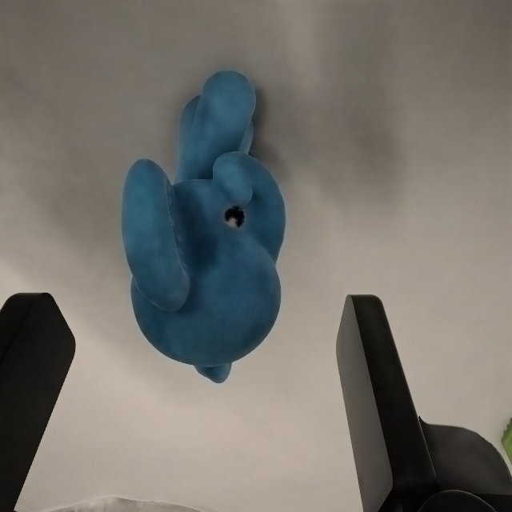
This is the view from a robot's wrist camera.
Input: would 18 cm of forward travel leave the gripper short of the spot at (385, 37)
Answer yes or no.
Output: no
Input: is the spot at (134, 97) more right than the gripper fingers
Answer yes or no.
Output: no
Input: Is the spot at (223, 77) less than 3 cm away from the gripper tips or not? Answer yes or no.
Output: no
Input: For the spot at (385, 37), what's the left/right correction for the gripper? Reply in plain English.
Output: The horizontal offset in the image from the tool tip to the spot at (385, 37) is 5.3 cm right.
